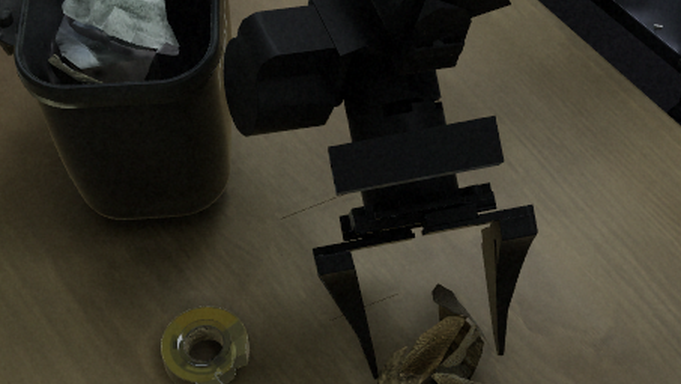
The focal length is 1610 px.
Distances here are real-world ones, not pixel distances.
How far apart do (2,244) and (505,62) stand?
380mm

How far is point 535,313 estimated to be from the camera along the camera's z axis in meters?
1.04

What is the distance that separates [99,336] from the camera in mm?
1048

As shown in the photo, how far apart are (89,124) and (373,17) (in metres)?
0.20

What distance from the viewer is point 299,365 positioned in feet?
3.38

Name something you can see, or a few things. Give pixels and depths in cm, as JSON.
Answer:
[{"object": "small yellow tape roll", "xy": [229, 324], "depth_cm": 103.1}, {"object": "crumpled brown paper", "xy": [447, 377], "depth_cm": 98.4}, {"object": "crumpled white paper", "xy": [134, 2], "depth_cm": 103.6}]

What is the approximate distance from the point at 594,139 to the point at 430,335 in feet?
0.76

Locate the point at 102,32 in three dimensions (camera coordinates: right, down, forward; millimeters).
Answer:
(-157, -105, 1059)

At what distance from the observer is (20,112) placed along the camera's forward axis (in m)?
1.16

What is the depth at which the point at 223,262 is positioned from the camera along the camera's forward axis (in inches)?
42.43

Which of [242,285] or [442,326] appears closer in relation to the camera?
[442,326]

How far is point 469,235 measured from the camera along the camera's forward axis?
108.2 centimetres

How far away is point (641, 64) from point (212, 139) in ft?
4.00

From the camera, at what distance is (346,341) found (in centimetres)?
103.9

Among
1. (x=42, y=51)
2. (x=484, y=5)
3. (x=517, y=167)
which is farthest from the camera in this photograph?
(x=517, y=167)

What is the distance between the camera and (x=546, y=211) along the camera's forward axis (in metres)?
1.09

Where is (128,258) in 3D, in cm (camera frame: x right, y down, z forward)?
(-14.3, 4.5, 108.3)

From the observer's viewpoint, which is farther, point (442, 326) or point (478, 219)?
point (442, 326)
